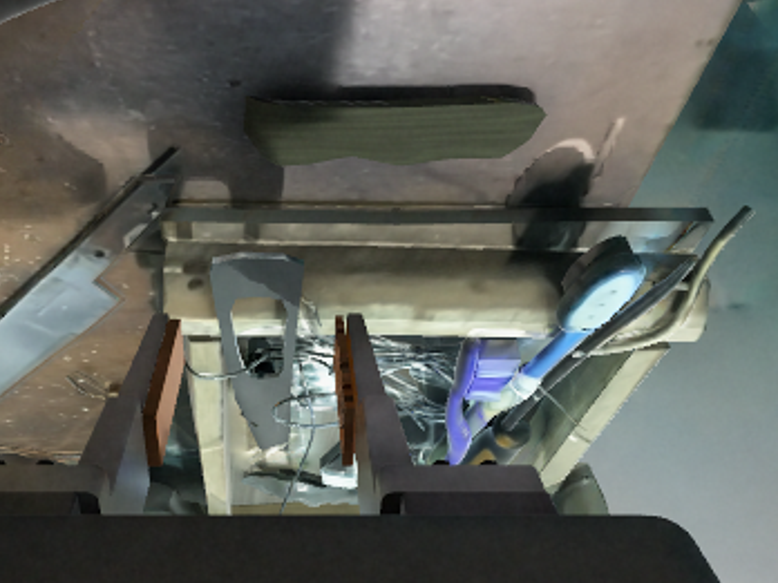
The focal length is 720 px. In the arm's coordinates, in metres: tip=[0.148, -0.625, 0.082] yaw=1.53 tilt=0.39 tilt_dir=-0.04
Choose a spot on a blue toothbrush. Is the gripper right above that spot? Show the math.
Blue toothbrush: pixel (593, 284)
Where the gripper would land: (262, 200)
Gap right in the picture ≈ 0.087 m
Gap up in the picture ≈ 0.008 m, ignoring height (the point only appears below the landing spot because of the viewpoint)
Picture right, in the arm's axes = (cos(yaw), sin(yaw)) = (cos(1.53), sin(1.53)) = (0.041, 0.999)
Picture up, in the arm's axes = (-sin(yaw), cos(yaw)) = (-0.999, 0.041)
Move = gap right × picture right + gap up × picture up = 0.087 × (0.041, 0.999) + 0.008 × (-0.999, 0.041) = (-0.004, 0.087) m
New position = tip + move = (0.148, -0.625) + (-0.004, 0.087) = (0.144, -0.538) m
Length of the move = √((-0.004)² + 0.087²) = 0.087 m
Lined up (within 0.02 m)? 0.087 ≥ 0.02, so no
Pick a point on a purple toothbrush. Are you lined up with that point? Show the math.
Purple toothbrush: pixel (484, 365)
Where the gripper would land: (262, 200)
Gap right in the picture ≈ 0.066 m
Gap up in the picture ≈ -0.030 m
Picture right, in the arm's axes = (cos(yaw), sin(yaw)) = (cos(1.53), sin(1.53)) = (0.041, 0.999)
Picture up, in the arm's axes = (-sin(yaw), cos(yaw)) = (-0.999, 0.041)
Move = gap right × picture right + gap up × picture up = 0.066 × (0.041, 0.999) + (-0.030) × (-0.999, 0.041) = (0.033, 0.065) m
New position = tip + move = (0.148, -0.625) + (0.033, 0.065) = (0.181, -0.560) m
Length of the move = √(0.033² + 0.065²) = 0.073 m
Lined up (within 0.02 m)? 0.073 ≥ 0.02, so no
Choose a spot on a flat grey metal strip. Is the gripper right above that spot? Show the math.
Flat grey metal strip: pixel (255, 392)
Where the gripper would land: (262, 200)
Gap right in the picture ≈ -0.003 m
Gap up in the picture ≈ -0.067 m
Picture right, in the arm's axes = (cos(yaw), sin(yaw)) = (cos(1.53), sin(1.53)) = (0.041, 0.999)
Picture up, in the arm's axes = (-sin(yaw), cos(yaw)) = (-0.999, 0.041)
Move = gap right × picture right + gap up × picture up = -0.003 × (0.041, 0.999) + (-0.067) × (-0.999, 0.041) = (0.067, -0.006) m
New position = tip + move = (0.148, -0.625) + (0.067, -0.006) = (0.215, -0.631) m
Length of the move = √(0.067² + (-0.006)²) = 0.067 m
Lined up (within 0.02 m)? 0.067 ≥ 0.02, so no
